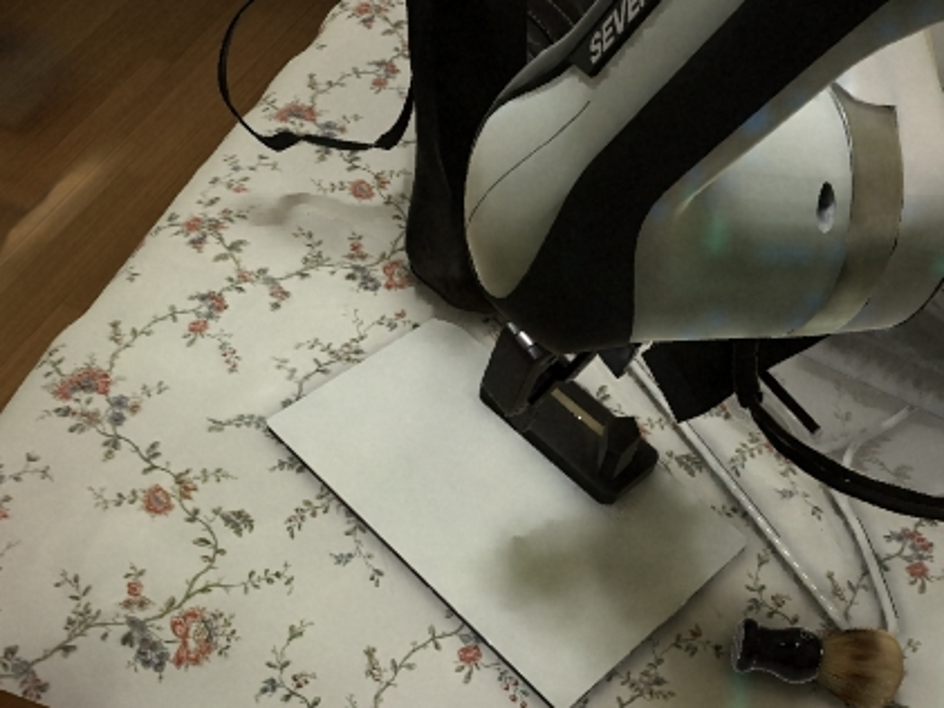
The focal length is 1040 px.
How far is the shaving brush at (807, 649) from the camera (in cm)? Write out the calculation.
Actual size ~ 10.3 cm
Endpoints: (737, 627), (901, 679)
Size in the image = sqrt((901 - 737)**2 + (679 - 627)**2) = 172 px
Depth = focal length * actual size / size in the image = 1040 * 10.3 / 172 = 62.3 cm
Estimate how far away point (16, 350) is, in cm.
178.1
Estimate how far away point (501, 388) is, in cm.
58.2
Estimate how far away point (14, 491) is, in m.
0.713
